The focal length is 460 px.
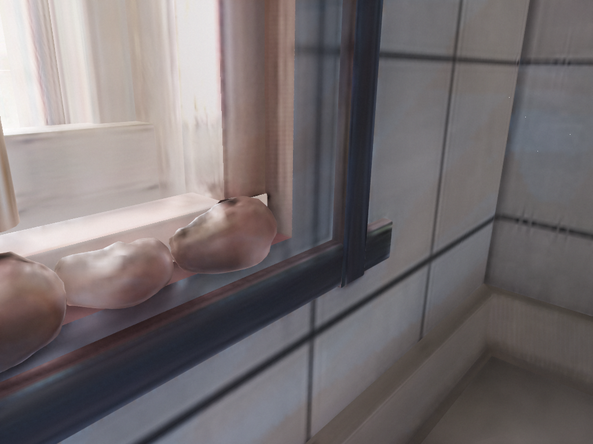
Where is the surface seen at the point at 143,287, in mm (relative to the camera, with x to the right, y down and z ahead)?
(-51, 22, 154)

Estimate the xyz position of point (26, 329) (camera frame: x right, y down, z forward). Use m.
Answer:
(-0.071, 0.028, 0.120)

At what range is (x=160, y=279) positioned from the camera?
0.158 metres

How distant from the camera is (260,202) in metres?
0.186

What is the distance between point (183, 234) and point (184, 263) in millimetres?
11

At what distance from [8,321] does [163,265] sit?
0.051m

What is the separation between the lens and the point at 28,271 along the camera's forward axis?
12.7 cm

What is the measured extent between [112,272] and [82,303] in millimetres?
16

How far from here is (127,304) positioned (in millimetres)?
156

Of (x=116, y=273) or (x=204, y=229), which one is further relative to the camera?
(x=204, y=229)

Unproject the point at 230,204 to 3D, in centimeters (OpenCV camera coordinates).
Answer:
(-2.6, -0.7, 18.1)

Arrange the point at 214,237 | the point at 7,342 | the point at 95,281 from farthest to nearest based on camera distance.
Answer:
the point at 214,237 → the point at 95,281 → the point at 7,342

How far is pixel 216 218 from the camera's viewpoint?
176 mm

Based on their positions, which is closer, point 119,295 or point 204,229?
point 119,295

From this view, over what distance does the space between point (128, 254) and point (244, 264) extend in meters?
0.044

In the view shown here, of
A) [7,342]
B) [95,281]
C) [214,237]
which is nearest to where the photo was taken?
[7,342]

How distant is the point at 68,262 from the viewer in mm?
151

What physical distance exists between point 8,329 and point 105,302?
0.119 ft

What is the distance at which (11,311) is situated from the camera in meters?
0.118

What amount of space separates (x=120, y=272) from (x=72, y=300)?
0.064ft

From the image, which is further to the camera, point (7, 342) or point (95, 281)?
point (95, 281)

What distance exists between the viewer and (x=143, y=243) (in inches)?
6.34

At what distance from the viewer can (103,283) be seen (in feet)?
0.489
